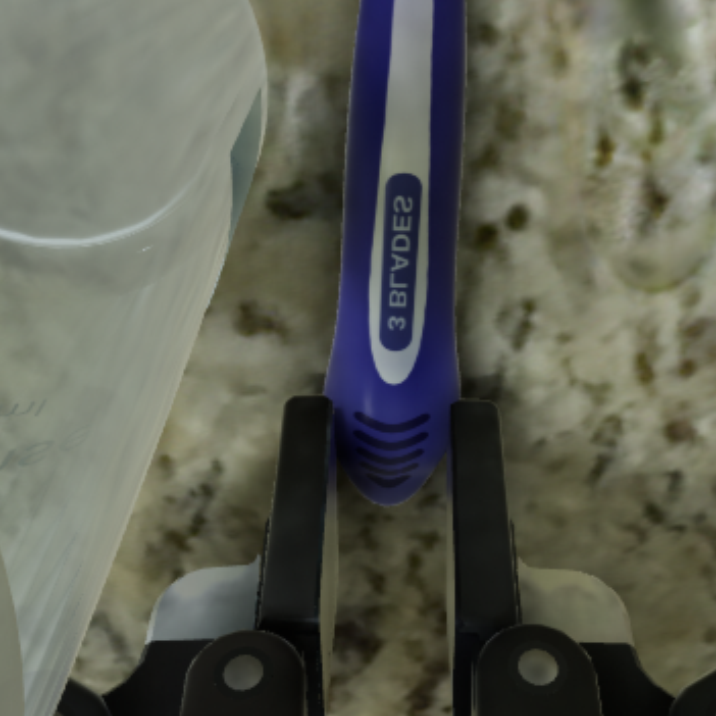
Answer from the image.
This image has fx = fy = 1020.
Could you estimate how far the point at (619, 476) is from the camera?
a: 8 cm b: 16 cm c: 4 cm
b: 16 cm
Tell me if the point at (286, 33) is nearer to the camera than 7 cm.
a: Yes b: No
b: No
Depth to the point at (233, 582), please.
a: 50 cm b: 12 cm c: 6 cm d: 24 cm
b: 12 cm
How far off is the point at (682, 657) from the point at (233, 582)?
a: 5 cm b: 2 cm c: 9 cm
c: 9 cm
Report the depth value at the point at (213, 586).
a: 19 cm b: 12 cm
b: 12 cm
